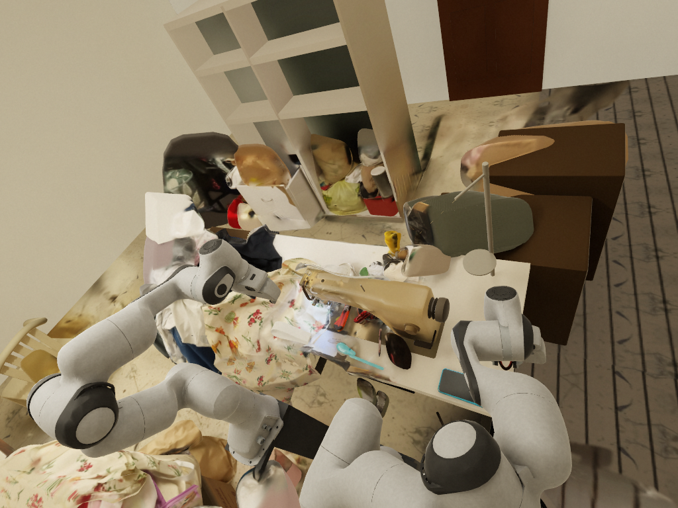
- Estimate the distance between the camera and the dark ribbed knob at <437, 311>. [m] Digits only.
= 1.02
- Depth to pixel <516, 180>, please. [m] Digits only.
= 1.61
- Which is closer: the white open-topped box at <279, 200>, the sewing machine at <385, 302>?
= sewing machine
